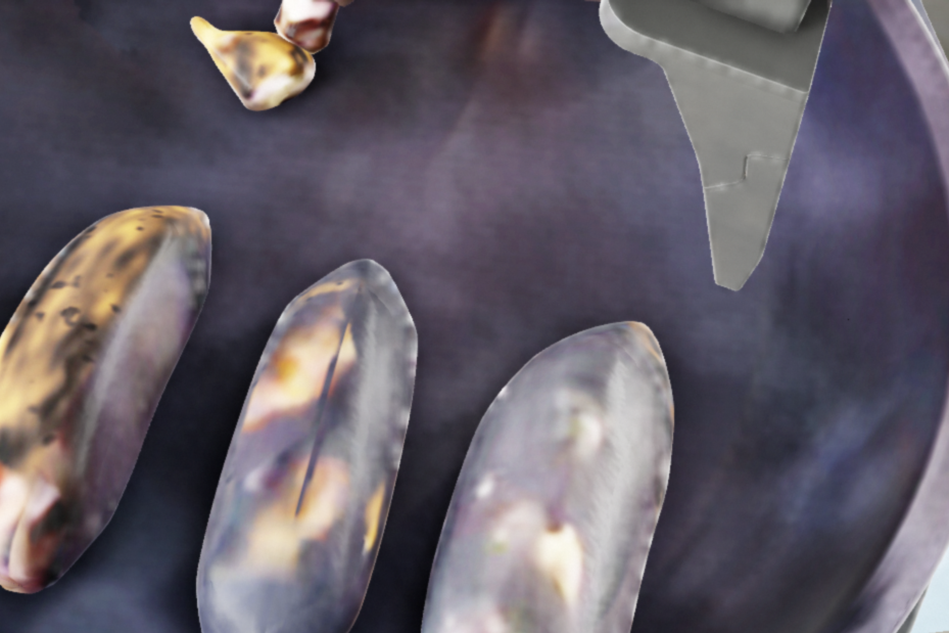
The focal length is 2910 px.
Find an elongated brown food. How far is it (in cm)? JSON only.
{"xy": [21, 426], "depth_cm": 46.1}
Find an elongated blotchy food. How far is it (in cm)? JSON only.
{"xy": [313, 492], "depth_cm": 46.0}
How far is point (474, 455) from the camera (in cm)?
47.6
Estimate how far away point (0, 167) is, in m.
0.522
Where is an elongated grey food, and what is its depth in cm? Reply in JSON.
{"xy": [590, 459], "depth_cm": 47.0}
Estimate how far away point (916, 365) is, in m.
0.511
